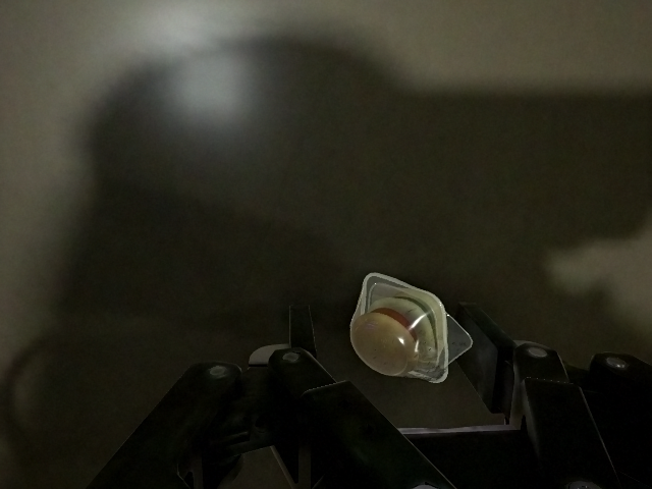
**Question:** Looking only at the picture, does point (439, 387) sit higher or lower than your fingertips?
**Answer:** lower

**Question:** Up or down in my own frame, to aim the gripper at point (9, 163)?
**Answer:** up

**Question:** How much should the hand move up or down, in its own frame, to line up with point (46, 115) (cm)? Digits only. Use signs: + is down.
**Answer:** -7.6

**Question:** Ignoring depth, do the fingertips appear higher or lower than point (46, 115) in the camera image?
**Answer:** lower

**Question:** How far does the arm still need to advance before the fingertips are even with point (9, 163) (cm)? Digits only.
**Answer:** 0.8

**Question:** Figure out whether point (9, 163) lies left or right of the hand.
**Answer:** left

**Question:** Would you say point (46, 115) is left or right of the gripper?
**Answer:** left

